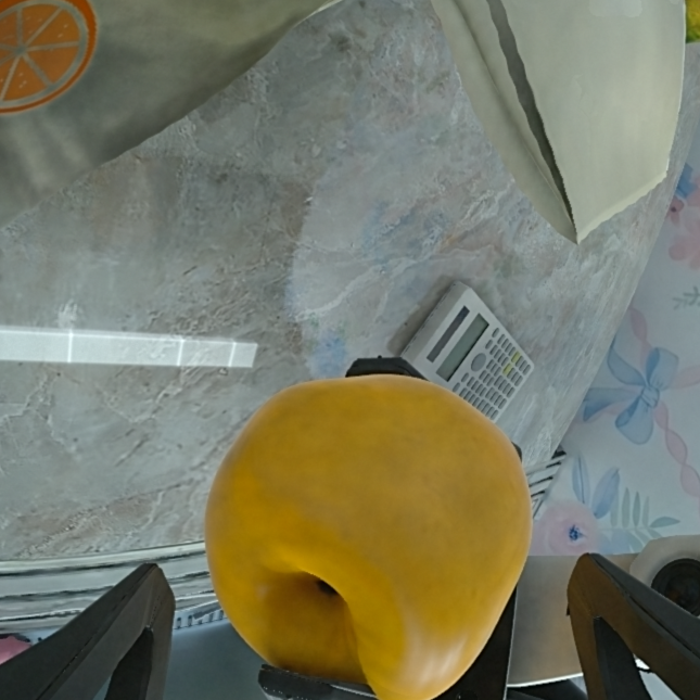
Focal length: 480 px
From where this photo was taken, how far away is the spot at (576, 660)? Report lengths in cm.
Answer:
12.0 cm.
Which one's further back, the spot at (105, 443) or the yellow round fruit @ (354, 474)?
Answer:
The spot at (105, 443).
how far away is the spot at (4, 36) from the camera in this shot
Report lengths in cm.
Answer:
11.4 cm.
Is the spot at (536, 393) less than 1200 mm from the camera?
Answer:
Yes.
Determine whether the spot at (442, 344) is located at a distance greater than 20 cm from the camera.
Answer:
Yes.
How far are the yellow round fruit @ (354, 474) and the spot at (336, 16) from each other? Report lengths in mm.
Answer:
240 mm.
